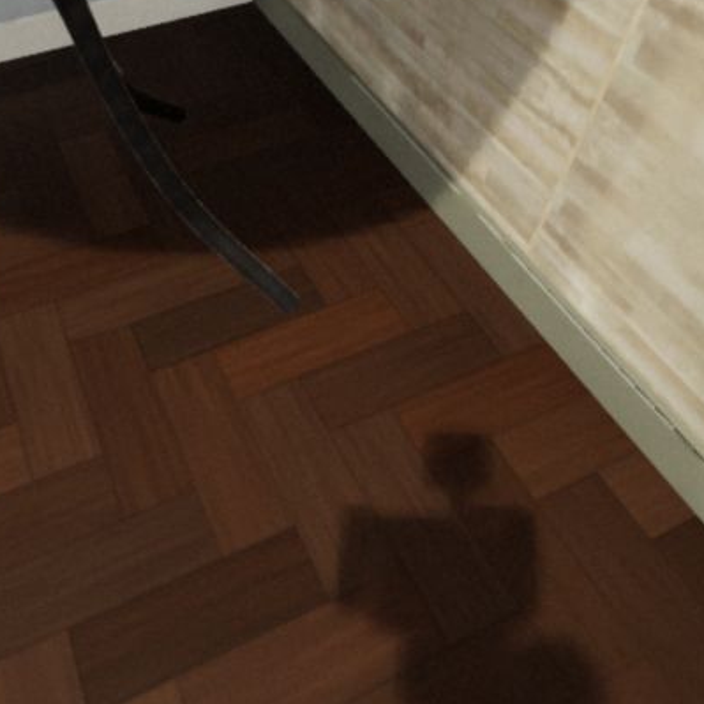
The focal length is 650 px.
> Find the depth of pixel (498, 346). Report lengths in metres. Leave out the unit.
0.734
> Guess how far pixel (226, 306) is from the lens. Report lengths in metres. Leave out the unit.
0.727
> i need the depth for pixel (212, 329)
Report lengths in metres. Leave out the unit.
0.708
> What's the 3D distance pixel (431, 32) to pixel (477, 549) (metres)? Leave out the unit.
0.544
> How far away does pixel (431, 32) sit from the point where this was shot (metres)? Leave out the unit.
0.729
